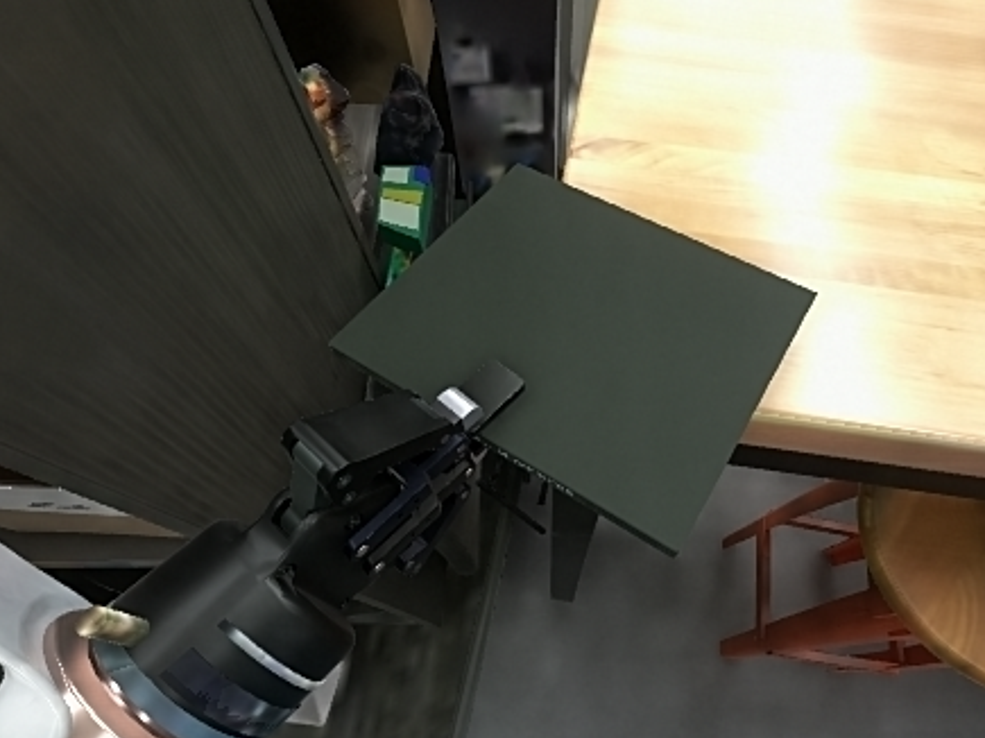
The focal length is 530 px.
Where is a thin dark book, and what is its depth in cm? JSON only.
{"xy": [666, 399], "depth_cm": 25.7}
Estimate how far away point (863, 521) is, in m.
0.59
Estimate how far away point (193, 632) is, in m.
0.17
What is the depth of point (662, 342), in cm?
27.3
